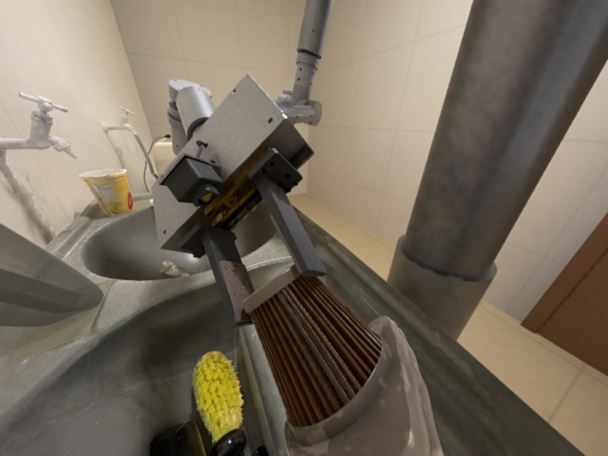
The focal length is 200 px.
**Estimate the true distance between the white wall tap at (x=39, y=122) and the yellow scrubbing brush at (x=221, y=377).**
About 59.2 centimeters

**Estimate the true distance between the spot at pixel (x=493, y=37) and the spot at pixel (x=401, y=391).**
About 34.1 centimeters

**Estimate the true distance between the spot at pixel (x=108, y=243) and the spot at pixel (x=488, y=28).**
About 83.5 centimeters

**Estimate the true distance between the spot at pixel (x=574, y=252) and the spot at pixel (x=603, y=91).**
About 70.5 centimeters

**distance from camera to the yellow scrubbing brush at (x=221, y=377)?**
About 34.6 centimeters

